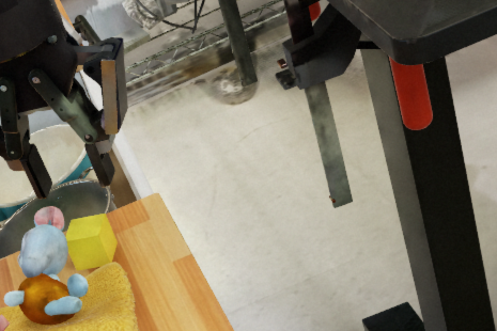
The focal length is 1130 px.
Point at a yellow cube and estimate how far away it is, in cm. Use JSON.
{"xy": [94, 240], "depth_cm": 85.8}
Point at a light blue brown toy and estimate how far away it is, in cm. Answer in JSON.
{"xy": [46, 256], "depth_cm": 79.8}
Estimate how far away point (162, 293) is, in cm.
81.9
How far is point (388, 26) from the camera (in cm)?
68.7
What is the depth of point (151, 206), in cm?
91.6
